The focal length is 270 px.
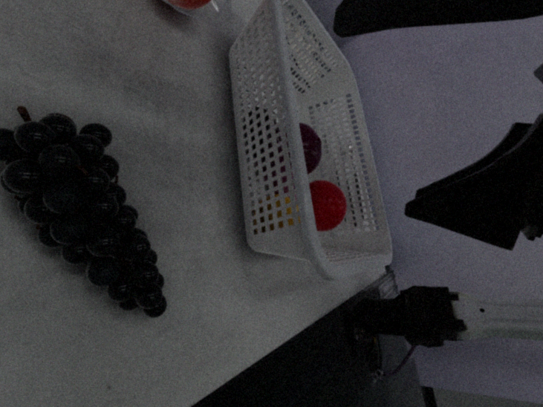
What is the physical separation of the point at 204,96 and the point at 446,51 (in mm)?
755

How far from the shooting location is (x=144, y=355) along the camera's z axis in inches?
7.70

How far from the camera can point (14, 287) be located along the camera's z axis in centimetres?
14.8

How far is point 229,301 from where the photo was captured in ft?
0.891

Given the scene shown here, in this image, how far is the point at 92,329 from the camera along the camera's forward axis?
17.3 centimetres

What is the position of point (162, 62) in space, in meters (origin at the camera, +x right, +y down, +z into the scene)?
(-0.112, -0.144, 0.270)

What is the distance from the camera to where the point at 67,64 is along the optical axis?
0.643ft

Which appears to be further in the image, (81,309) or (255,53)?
(255,53)

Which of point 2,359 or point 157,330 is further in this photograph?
point 157,330

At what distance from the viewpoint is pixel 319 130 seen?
49.3 centimetres

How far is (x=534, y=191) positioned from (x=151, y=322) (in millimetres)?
293

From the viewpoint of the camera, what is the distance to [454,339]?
443mm

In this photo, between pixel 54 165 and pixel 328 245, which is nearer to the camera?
pixel 54 165

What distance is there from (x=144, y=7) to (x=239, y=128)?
0.152 m

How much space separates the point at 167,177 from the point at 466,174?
1.029ft

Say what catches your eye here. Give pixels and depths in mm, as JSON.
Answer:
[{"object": "white plastic basket", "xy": [341, 261], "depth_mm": 269}]

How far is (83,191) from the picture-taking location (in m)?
0.139

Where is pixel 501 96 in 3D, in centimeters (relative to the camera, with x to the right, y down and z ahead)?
(56.5, -26.4, 66.6)
